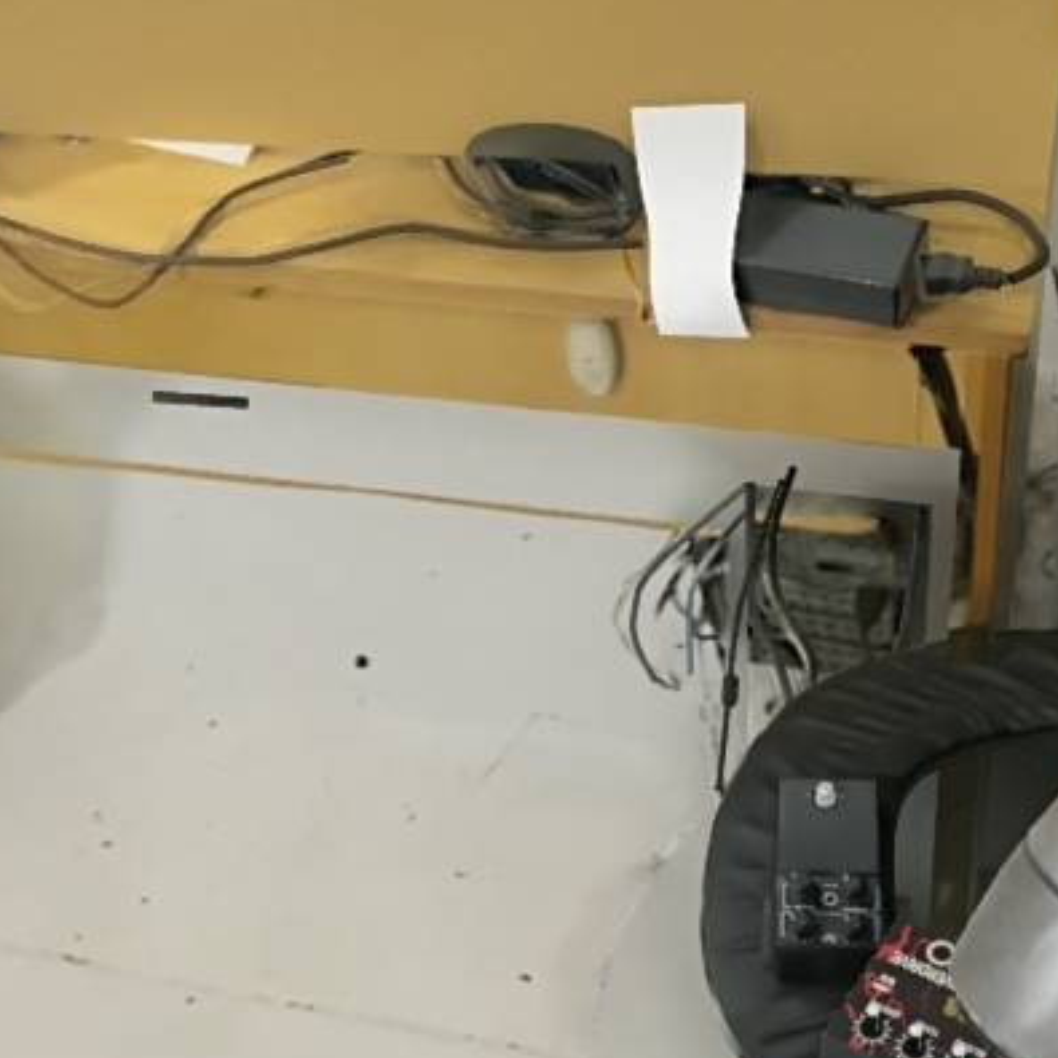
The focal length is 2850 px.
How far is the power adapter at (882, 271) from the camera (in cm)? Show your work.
True size ≈ 13.8 cm
Opposite edges: (734, 237), (974, 292)
Apparent size = √((974 - 734)² + (292 - 237)²) = 246 px
Distance from the camera = focal length × true size / apparent size = 2850 × 13.8 / 246 = 159.9 cm
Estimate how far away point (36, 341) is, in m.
1.811
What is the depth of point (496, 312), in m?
1.692
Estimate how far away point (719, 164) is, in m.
1.673
